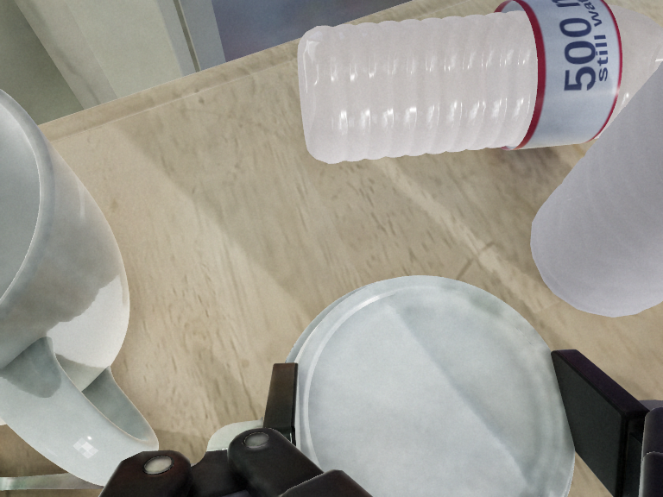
Of pixel (317, 6) and pixel (211, 243), the camera is farther from pixel (317, 6).
Between pixel (116, 462) and pixel (119, 198), the greater distance from the camera belongs to pixel (119, 198).
The picture puts pixel (250, 356) at a depth of 9.3in.
The camera is separated from pixel (59, 316) by 5.9in.
The camera's distance to pixel (252, 16) comes out to 57.3in.
The distance from pixel (116, 462) to pixel (119, 198) is 5.6in.
